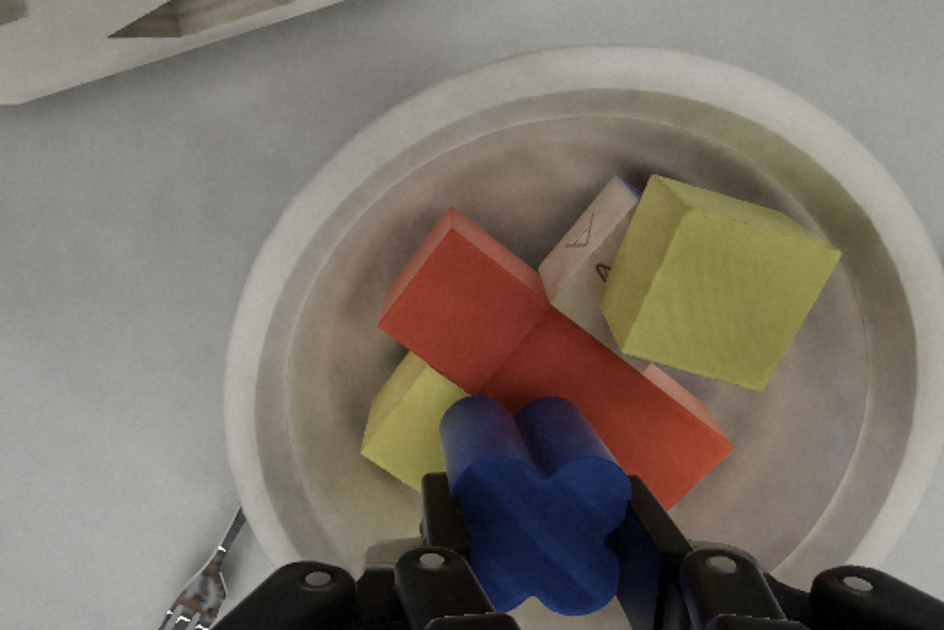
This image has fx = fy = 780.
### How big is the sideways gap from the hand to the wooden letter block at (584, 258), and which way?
14 millimeters to the right.

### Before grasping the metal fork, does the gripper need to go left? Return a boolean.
True

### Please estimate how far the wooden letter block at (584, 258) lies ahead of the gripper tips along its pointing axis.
24 millimeters.

